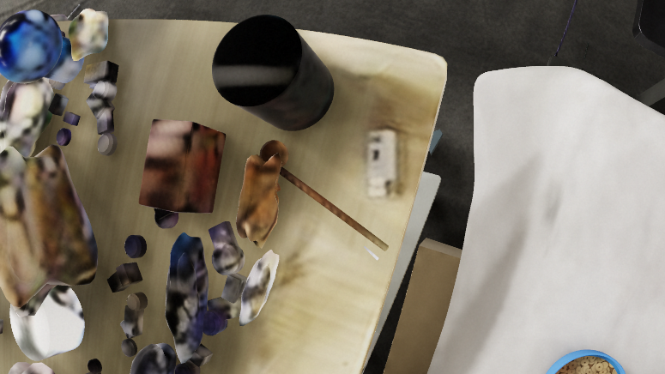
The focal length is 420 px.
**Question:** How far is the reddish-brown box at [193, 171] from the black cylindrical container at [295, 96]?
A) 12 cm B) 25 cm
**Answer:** A) 12 cm

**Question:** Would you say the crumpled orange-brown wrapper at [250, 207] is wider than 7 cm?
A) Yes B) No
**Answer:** B) No

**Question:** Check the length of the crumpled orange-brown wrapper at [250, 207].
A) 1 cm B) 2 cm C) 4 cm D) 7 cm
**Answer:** D) 7 cm

